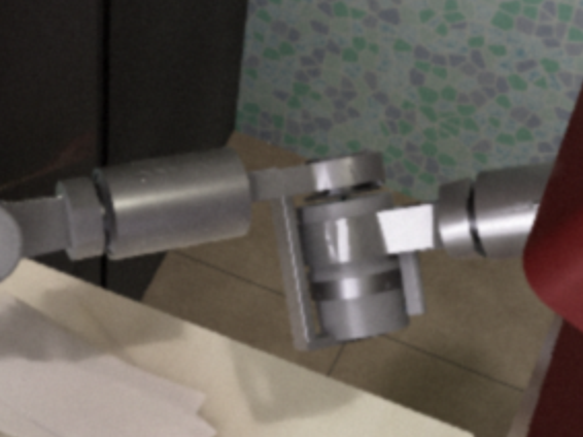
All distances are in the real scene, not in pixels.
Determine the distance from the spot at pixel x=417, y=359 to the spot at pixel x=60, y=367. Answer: 1066 mm
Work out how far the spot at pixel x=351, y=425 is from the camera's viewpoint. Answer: 1133 mm
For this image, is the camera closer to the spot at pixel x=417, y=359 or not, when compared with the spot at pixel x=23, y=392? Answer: No
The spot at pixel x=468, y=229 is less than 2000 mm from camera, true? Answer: Yes
